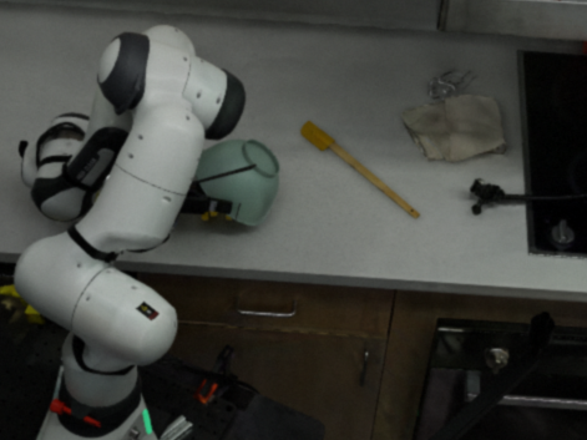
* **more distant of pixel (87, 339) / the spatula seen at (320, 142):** spatula seen at (320, 142)
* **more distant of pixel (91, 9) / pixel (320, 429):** pixel (91, 9)
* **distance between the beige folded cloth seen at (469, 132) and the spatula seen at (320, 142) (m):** 0.3
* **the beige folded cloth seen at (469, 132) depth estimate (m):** 3.0
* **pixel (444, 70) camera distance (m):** 3.1
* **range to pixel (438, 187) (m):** 3.0
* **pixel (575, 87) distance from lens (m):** 3.1
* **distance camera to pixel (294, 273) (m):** 2.8
